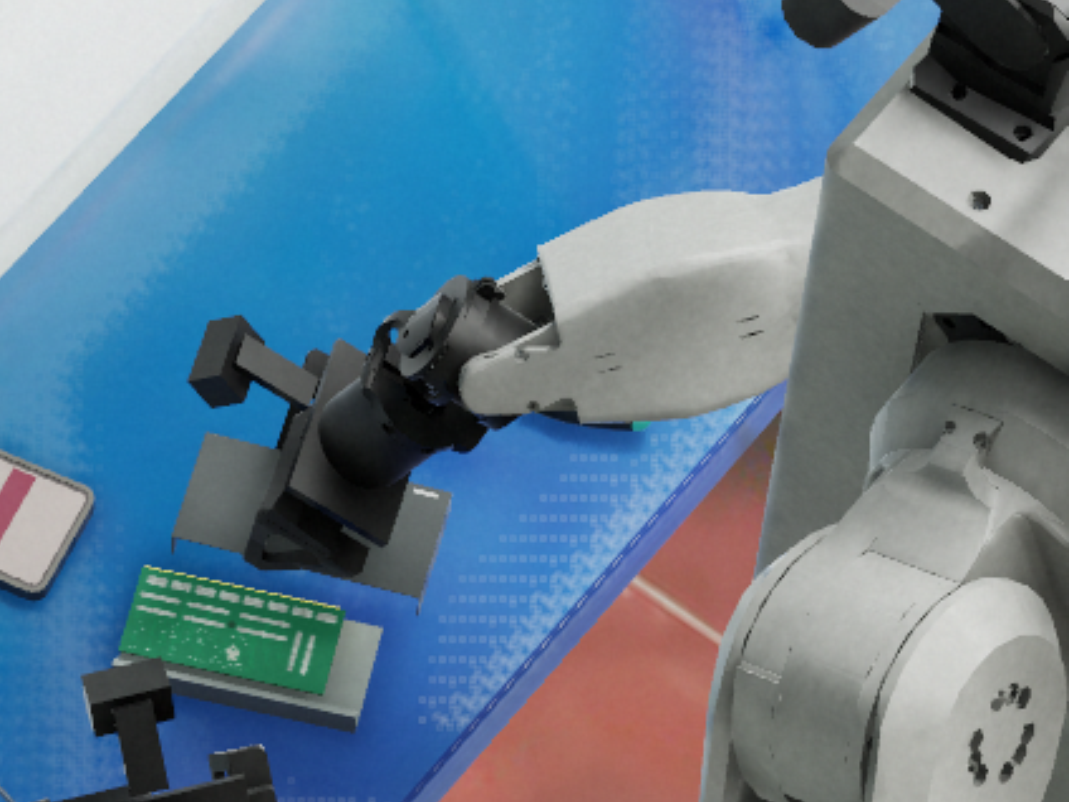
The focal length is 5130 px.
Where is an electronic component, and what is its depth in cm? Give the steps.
Pixel: (260, 669)
Edges: (126, 622), (370, 675)
Size in the image = √((370 - 126)² + (675 - 622)²) = 250 px
Real size ≈ 14.1 cm
Depth = focal length · real size / size in the image = 5130 · 14.1 / 250 = 289.3 cm
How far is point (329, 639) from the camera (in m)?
2.899
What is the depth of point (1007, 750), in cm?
205.5
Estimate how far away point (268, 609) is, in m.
2.908
